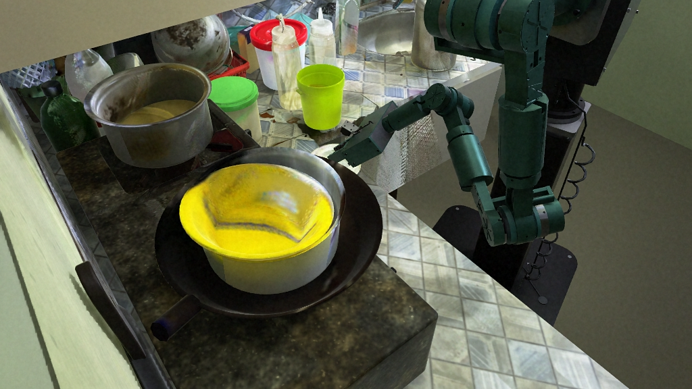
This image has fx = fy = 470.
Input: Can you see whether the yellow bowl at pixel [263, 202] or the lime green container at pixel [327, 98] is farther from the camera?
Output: lime green container
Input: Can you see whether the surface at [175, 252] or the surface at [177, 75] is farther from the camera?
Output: surface at [177, 75]
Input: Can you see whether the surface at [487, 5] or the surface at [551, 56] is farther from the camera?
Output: surface at [551, 56]
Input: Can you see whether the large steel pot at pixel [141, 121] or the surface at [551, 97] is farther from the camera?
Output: surface at [551, 97]
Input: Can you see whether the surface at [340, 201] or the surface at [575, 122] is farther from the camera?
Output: surface at [575, 122]
